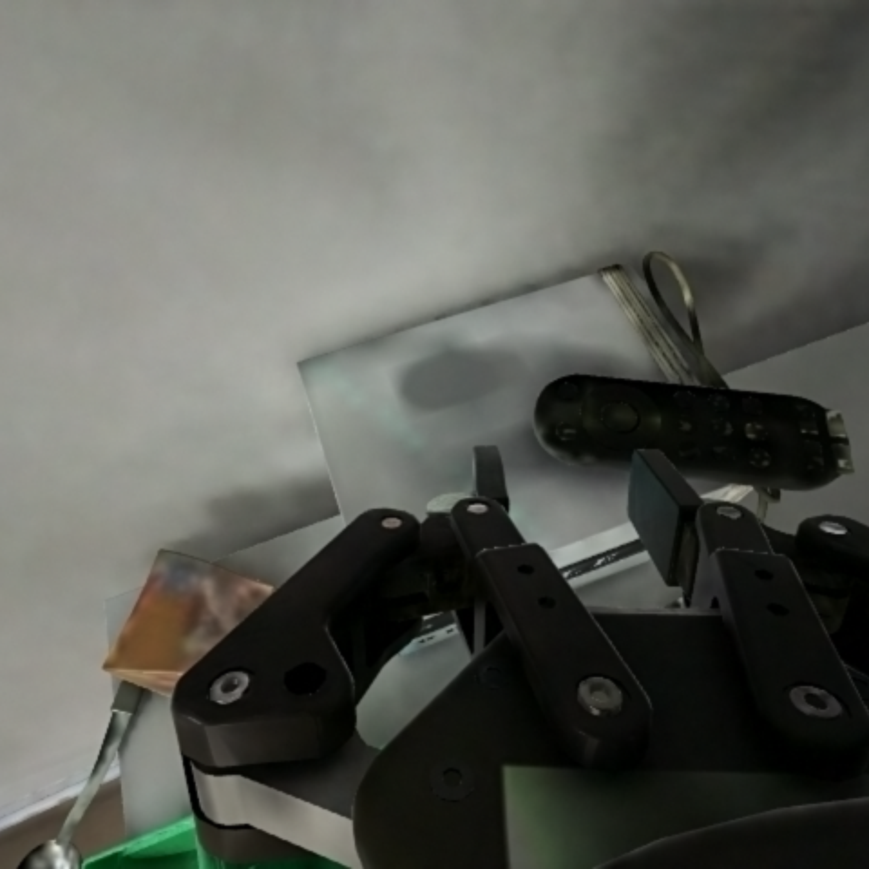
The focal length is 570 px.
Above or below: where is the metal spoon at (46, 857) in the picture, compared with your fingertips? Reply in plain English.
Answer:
The metal spoon at (46, 857) appears below the fingertips in the picture.
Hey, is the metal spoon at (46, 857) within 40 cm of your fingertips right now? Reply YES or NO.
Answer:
YES
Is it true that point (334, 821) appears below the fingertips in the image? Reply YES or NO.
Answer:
YES.
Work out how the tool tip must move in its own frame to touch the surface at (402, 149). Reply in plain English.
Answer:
5.1 cm to the left, 9.3 cm up and 5.4 cm forward to get there.
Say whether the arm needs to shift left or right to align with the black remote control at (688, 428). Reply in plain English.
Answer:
Going by the photo, right.
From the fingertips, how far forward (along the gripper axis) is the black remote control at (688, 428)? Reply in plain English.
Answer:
Estimated 5.0 cm.
